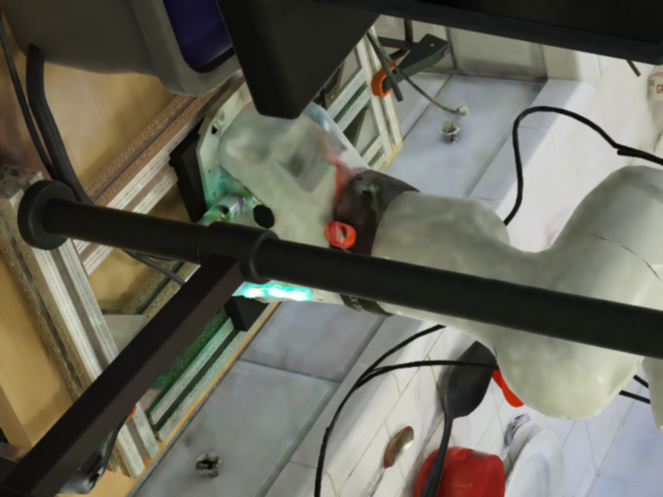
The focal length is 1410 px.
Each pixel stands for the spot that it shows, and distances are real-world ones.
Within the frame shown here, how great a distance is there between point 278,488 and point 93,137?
1.682 ft

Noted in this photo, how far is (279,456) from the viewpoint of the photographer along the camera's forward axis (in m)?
1.57

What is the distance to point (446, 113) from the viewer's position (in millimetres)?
2008

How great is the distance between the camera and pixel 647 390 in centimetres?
235.6

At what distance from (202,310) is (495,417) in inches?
39.74

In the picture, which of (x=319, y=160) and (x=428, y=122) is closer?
(x=319, y=160)

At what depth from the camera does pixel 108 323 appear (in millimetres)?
1179

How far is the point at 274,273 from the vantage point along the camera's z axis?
954 mm

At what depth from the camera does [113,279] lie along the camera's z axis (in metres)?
1.23

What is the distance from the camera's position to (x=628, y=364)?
42.75 inches

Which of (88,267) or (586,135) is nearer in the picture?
(88,267)

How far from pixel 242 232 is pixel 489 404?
37.53 inches

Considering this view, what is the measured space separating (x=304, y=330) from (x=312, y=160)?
52.9cm

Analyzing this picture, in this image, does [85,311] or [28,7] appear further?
[85,311]

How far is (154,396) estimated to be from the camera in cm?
124.7

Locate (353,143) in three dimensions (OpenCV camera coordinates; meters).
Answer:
(0.023, -0.109, 1.471)

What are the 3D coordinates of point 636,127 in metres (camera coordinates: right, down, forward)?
(0.470, -0.187, 2.173)
